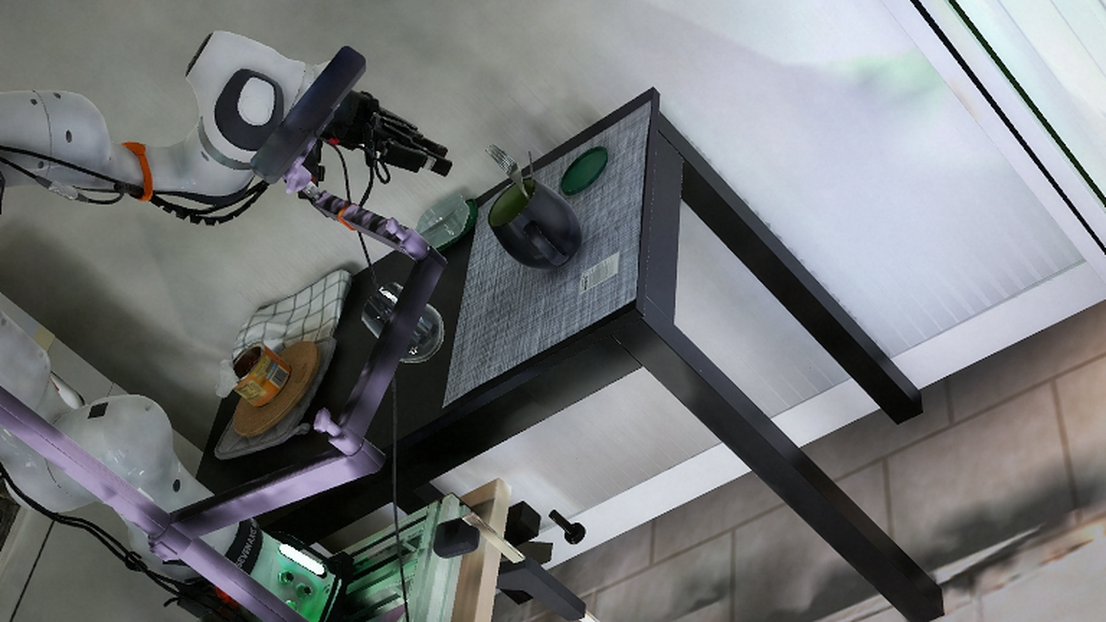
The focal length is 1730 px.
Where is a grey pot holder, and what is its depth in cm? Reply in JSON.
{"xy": [290, 426], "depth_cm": 260.2}
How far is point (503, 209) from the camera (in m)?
2.39
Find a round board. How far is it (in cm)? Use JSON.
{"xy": [301, 366], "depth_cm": 269.3}
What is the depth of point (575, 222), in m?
2.36
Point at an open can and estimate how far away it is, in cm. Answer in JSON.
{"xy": [258, 379], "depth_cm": 266.3}
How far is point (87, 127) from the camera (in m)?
2.00
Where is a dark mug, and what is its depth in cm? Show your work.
Location: (542, 236)
Edge pixels: (502, 192), (570, 260)
Span in the image = sqrt((570 - 502)^2 + (260 - 192)^2) = 96 px
Physical span ≈ 13.4 cm
Distance = focal length * physical span / span in the image = 1730 * 13.4 / 96 = 241.5 cm
